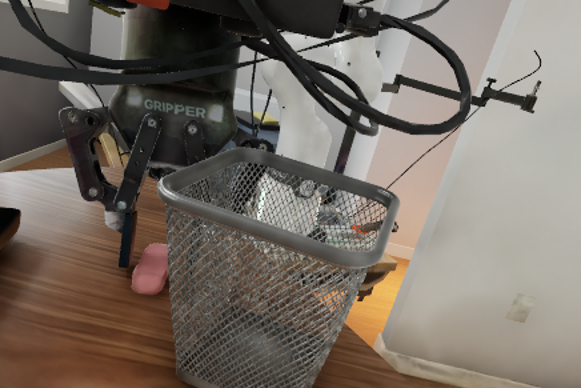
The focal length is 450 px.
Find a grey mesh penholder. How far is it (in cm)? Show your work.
Position in the image: (283, 358)
Endpoints: (196, 386), (296, 160)
Span in the image = sqrt((296 - 196)**2 + (386 - 160)**2) = 247 px
Actual span ~ 13.5 cm
Distance = focal length * actual span / span in the image = 450 * 13.5 / 247 = 24.6 cm
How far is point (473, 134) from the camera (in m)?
1.60
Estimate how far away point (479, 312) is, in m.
1.88
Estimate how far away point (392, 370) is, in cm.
28.2
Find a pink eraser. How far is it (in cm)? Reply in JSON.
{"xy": [156, 276], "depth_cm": 30.3}
